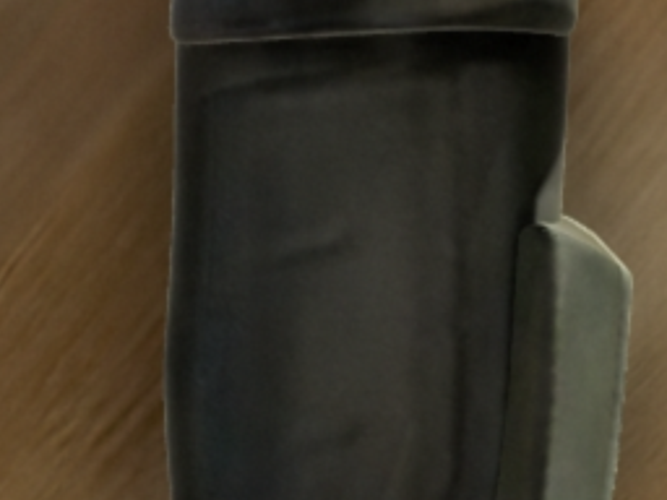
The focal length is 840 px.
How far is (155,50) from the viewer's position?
4.97 inches

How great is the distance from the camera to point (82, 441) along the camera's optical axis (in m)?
0.135

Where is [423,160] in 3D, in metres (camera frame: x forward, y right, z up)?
(0.086, 0.009, 0.009)

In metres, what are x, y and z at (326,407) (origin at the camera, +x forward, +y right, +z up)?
(0.090, -0.001, -0.017)

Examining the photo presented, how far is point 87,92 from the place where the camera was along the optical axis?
127 mm

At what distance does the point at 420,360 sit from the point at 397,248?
0.49 inches

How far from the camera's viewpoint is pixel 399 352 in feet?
0.292

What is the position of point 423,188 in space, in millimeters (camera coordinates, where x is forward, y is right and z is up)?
(87, 9, 6)

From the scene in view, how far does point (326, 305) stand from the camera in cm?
8.8

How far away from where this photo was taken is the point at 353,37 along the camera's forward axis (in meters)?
0.085

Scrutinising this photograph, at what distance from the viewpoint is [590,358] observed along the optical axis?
0.308 feet

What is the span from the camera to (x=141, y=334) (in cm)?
13.3

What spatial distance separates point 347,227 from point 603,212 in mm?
61

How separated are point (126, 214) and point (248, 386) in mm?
50

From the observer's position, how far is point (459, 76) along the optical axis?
3.36 inches

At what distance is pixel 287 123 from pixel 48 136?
5.8 centimetres
